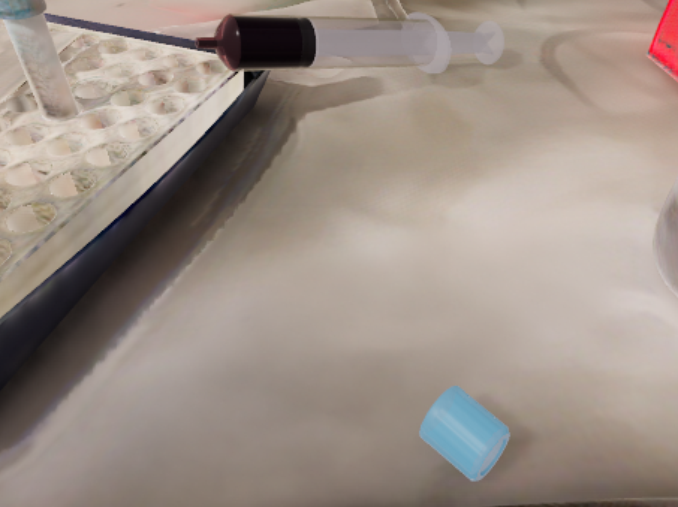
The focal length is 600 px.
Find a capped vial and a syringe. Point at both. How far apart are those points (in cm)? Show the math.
Capped vial: at (50, 99), depth ≈ 20.1 cm
Syringe: at (240, 51), depth ≈ 22.1 cm
Offset across the image ≈ 6.2 cm
Depth offset = 22.1 − 20.1 = 2.0 cm
Distance = √(offset across the image² + depth offset²) = √(6.2² + 2.0²) = 6.5 cm
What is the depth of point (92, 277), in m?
0.17
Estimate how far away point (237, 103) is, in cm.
22.3
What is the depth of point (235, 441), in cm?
14.2
